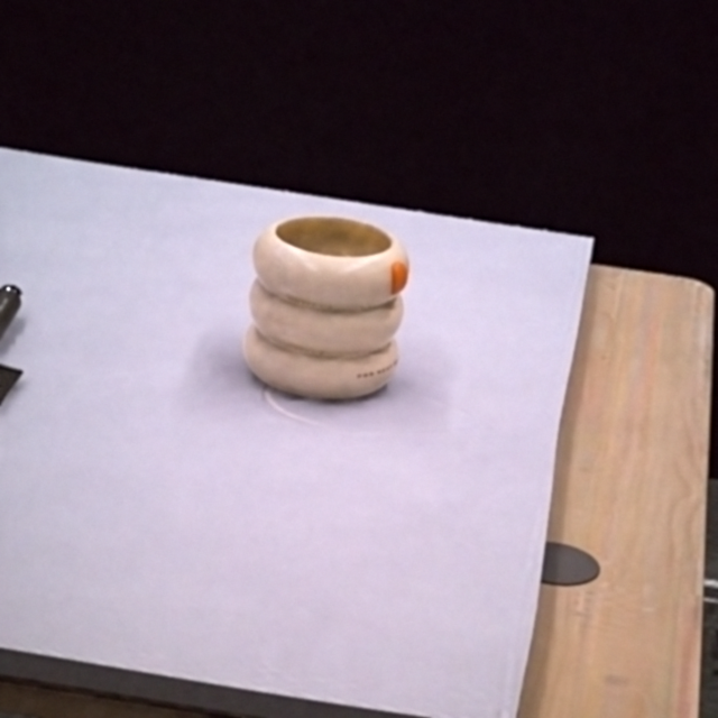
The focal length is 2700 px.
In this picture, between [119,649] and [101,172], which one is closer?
[119,649]

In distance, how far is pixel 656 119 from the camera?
2.860m

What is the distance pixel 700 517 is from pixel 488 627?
269mm

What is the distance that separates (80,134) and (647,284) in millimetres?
1016

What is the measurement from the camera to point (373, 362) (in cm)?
176.9

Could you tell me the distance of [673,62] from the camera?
2839 millimetres

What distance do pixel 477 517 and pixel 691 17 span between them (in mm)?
1306

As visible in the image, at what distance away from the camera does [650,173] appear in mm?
2881

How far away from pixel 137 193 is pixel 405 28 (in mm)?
832

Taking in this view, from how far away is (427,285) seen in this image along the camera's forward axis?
1.994 meters

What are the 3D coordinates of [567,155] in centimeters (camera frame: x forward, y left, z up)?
(290.3, -22.3, 21.9)

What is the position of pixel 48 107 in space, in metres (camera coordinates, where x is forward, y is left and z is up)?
(2.959, 0.339, 0.276)

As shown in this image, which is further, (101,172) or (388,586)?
(101,172)

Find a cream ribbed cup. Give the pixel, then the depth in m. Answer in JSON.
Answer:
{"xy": [333, 300], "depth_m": 1.738}

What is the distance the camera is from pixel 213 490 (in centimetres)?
162.6

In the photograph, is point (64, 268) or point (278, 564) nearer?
point (278, 564)

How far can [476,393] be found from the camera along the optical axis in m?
1.812

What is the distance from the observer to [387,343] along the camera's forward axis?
178.8 cm
